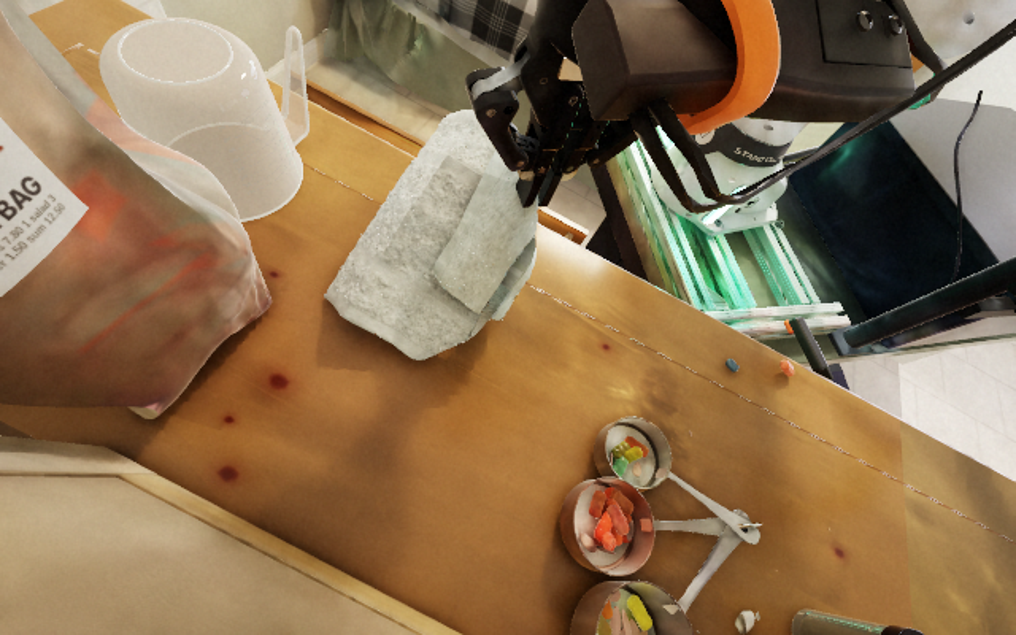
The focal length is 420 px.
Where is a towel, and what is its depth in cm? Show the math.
Position in the image: (432, 250)
Edges: (385, 199), (520, 288)
Size in the image = √((520 − 385)² + (288 − 199)²) = 162 px
Physical size ≈ 14.8 cm
Depth = focal length × physical size / size in the image = 420 × 14.8 / 162 = 38.4 cm
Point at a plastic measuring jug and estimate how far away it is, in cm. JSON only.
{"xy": [251, 150], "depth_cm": 35.4}
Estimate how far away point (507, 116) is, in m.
0.23
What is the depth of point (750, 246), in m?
0.71
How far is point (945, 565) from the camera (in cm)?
42.3
